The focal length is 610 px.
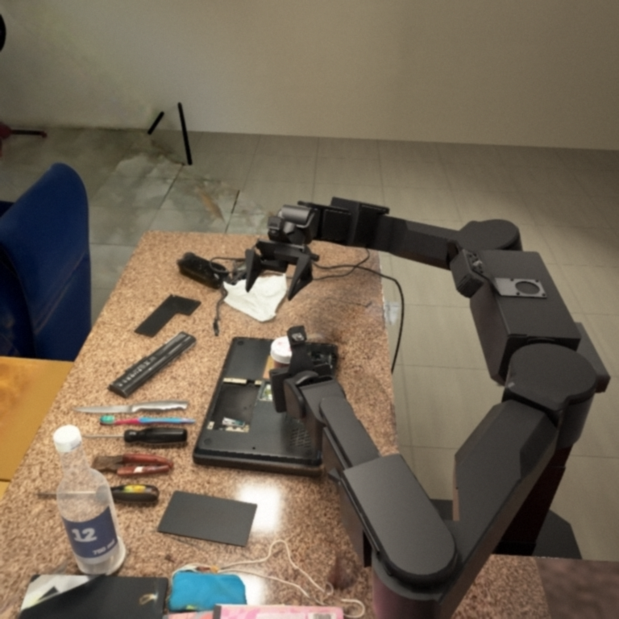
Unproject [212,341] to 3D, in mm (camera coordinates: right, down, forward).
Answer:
(-217, 71, 1371)

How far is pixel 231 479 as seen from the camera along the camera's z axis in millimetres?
1065

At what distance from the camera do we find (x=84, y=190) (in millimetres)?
2403

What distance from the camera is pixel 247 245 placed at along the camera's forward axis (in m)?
1.72

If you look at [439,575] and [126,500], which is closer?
[439,575]

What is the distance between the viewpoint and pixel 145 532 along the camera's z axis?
3.202 ft

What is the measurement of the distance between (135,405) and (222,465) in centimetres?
23.5

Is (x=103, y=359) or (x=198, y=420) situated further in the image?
(x=103, y=359)

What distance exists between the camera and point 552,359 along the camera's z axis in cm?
89.3

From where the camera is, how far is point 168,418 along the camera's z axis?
45.78 inches

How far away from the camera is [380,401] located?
1.23 m

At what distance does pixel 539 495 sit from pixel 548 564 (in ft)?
1.00

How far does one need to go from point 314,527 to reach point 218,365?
44.0 centimetres

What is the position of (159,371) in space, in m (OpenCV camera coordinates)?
(-0.311, 0.130, 1.278)

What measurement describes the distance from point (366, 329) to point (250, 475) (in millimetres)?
487

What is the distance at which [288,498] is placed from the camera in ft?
3.40

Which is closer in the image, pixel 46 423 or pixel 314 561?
pixel 314 561

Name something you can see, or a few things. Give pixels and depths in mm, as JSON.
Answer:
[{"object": "black laptop battery", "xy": [141, 375], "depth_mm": 1242}, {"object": "black rectangular panel", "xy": [238, 515], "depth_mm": 1002}, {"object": "clear bottle", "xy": [88, 527], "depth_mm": 834}, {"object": "red handled pliers", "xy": [101, 463], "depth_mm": 1069}, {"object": "blue pouch", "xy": [183, 594], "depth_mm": 876}, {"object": "steel knife", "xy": [112, 409], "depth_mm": 1188}]
